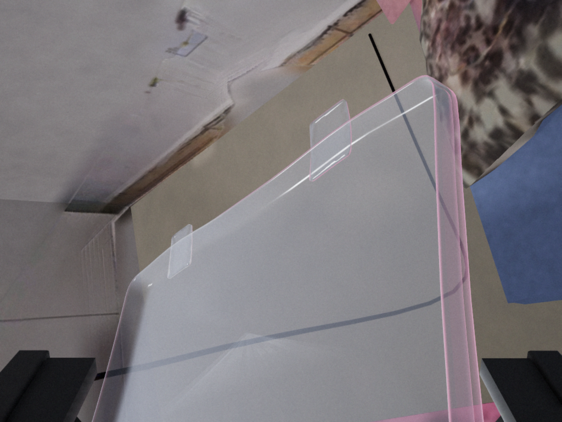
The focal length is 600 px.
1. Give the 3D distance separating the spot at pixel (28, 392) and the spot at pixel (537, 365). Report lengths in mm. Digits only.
75
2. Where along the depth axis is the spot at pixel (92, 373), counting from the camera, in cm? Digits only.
9.2
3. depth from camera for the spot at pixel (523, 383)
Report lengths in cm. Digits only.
8.7
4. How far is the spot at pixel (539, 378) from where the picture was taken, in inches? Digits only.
3.5
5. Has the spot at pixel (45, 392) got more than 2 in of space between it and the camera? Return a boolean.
True
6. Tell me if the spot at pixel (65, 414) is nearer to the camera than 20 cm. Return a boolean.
True
